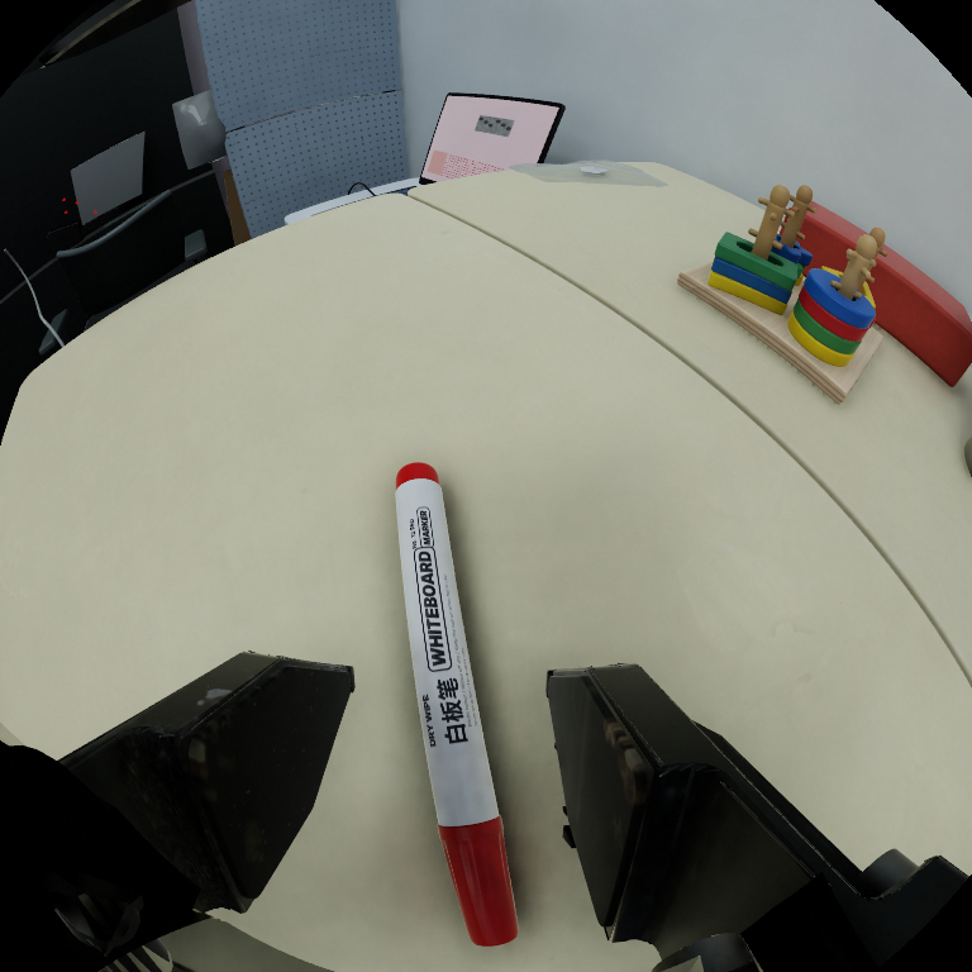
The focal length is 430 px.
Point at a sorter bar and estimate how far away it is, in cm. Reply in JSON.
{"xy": [739, 253], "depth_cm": 18.4}
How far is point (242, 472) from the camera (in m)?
0.15
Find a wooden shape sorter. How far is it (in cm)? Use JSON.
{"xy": [773, 338], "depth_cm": 18.7}
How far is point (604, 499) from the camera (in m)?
0.14
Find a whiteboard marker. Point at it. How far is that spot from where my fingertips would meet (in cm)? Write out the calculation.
Where the fingertips would meet: at (449, 682), depth ~ 8.0 cm
Whiteboard marker: at (465, 771), depth ~ 8.2 cm
Ahead = object depth - fingertip depth = 8.2 - 8.0 = 0.2 cm
Right of the fingertips ~ 0.3 cm
Down from the fingertips ~ 2.5 cm
Straight-line distance = sqrt(ahead**2 + right**2 + down**2) = sqrt(0.2**2 + 0.3**2 + 2.5**2) = 2.5 cm
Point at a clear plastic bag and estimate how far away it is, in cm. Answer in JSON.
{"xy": [629, 176], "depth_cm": 36.6}
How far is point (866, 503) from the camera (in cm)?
13.8
